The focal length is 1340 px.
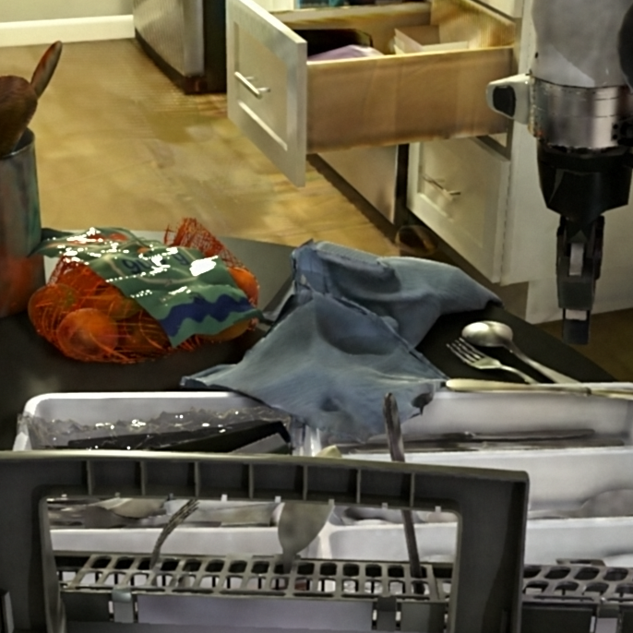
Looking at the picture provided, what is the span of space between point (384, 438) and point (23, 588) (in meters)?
0.444

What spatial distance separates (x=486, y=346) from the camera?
125.9cm

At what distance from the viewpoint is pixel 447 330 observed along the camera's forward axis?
1286 mm

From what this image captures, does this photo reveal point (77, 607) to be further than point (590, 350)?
No

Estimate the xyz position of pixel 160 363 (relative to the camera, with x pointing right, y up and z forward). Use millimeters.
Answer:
(-141, -42, 1222)

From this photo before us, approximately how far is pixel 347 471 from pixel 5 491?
0.164 m

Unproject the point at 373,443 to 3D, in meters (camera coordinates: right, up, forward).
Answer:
(0.046, -0.102, 1.081)

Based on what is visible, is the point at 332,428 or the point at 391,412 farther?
the point at 332,428

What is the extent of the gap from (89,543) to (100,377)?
11.94 inches

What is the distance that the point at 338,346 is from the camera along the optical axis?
1143 millimetres

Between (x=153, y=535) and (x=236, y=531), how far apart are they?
5.6 cm

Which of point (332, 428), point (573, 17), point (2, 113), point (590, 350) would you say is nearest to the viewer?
point (573, 17)

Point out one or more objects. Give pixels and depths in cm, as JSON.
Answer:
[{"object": "knife", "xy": [466, 386], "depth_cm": 108.7}, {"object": "utensil", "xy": [105, 521], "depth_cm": 94.9}, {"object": "blue towel", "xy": [310, 370], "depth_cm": 108.0}]

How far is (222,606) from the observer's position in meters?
0.680

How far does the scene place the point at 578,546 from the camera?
936mm

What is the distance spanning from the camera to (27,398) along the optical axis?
3.815 ft

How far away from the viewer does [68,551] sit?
0.759 metres

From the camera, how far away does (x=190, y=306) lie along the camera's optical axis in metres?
1.201
